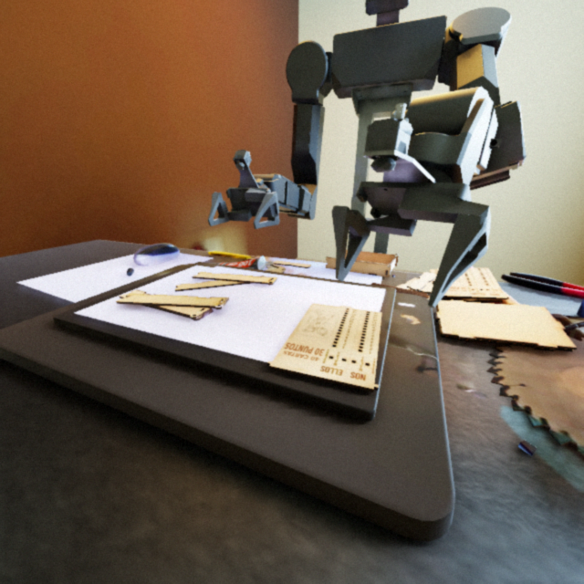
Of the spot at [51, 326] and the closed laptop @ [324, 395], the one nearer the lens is the closed laptop @ [324, 395].
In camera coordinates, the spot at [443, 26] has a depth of 61.6 cm.
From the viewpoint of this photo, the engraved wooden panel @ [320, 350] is 24.2 cm away.
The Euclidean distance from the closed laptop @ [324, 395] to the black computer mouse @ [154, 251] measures 54.6 cm.
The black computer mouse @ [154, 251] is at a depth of 60.0 cm.
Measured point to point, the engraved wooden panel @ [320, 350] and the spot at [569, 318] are 33.7 cm apart.
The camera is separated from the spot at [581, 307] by 37.2 cm.
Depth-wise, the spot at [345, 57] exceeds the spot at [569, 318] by 35.9 cm.
